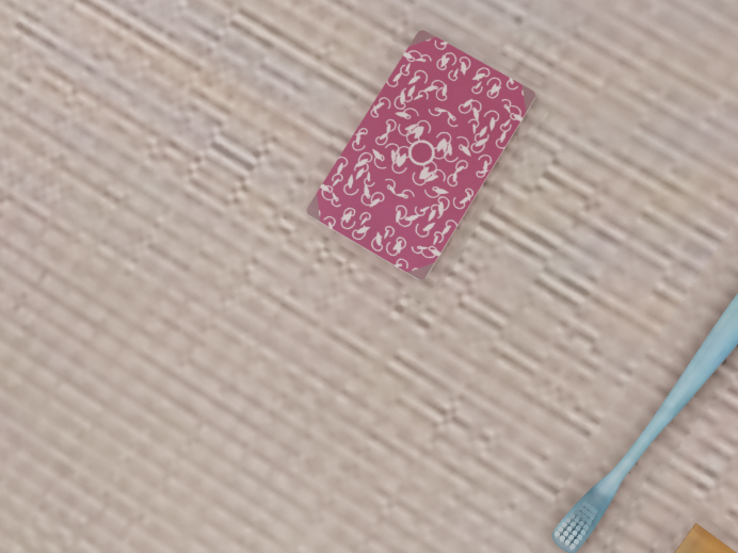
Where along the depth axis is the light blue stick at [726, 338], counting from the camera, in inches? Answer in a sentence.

The depth is 22.9 in.

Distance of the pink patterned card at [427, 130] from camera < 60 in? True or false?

true

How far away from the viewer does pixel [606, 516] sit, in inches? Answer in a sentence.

It's roughly 22.8 in from the lens.

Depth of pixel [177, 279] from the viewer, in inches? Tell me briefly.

Roughly 23.8 in from the viewpoint.

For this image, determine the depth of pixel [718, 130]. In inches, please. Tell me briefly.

Approximately 23.9 in.

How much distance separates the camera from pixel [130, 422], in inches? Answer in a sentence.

It's roughly 23.4 in from the lens.

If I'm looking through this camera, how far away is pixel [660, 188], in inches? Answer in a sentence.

The depth is 23.8 in.

